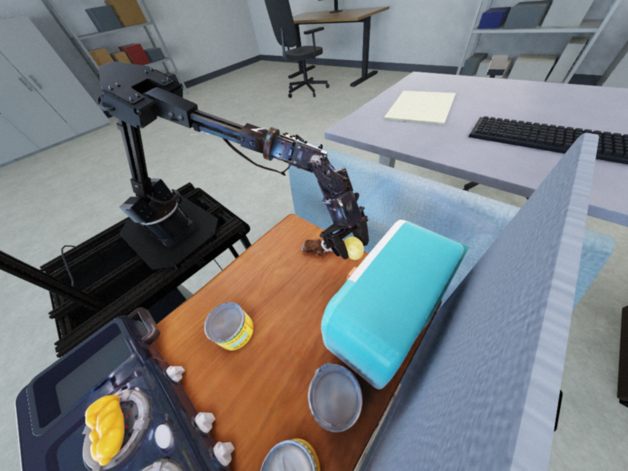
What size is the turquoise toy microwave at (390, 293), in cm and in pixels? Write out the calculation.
Physical size ≈ 22.4 cm
Edge pixels: (345, 363), (432, 231)
Apparent size = √((432 − 345)² + (363 − 231)²) = 158 px
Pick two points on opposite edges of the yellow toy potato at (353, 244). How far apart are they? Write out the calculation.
Physical size ≈ 4.3 cm
Edge pixels: (351, 236), (358, 259)
Apparent size = √((358 − 351)² + (259 − 236)²) = 24 px
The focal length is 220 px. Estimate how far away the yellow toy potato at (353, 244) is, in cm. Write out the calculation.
Depth = focal length × physical size ÷ apparent size = 220 × 4.3 ÷ 24 = 39.4 cm
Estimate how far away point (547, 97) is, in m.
0.807
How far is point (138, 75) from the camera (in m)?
0.310
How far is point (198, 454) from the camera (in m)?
0.280
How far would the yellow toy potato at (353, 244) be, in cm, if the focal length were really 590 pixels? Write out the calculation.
Depth = focal length × physical size ÷ apparent size = 590 × 4.3 ÷ 24 = 105.7 cm
